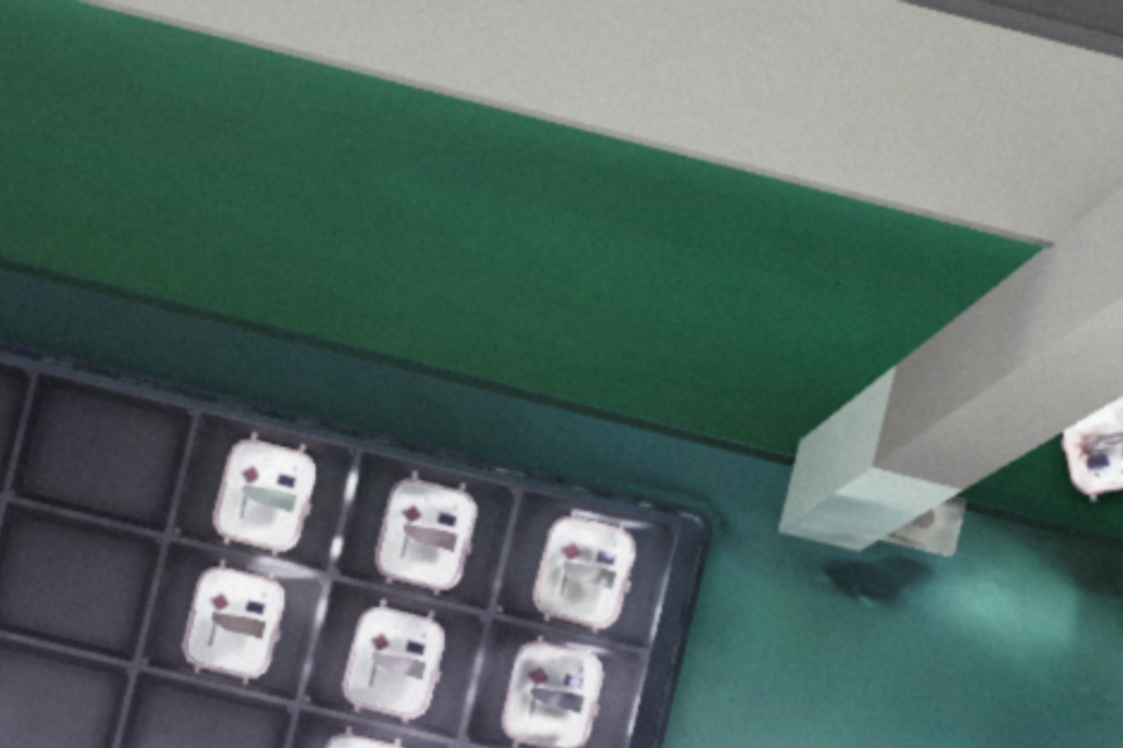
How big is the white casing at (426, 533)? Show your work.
Actual span ~ 4.7 cm
Edge pixels: (414, 585), (439, 485)
Span in the image = sqrt((439 - 414)**2 + (585 - 485)**2) = 103 px
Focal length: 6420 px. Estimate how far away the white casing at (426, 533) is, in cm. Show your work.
Depth = focal length * actual span / span in the image = 6420 * 4.7 / 103 = 293.0 cm
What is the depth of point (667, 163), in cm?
289.7
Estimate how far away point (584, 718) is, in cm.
286.9
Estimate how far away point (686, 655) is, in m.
2.881
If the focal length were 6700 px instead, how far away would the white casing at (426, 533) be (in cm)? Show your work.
Depth = focal length * actual span / span in the image = 6700 * 4.7 / 103 = 305.7 cm
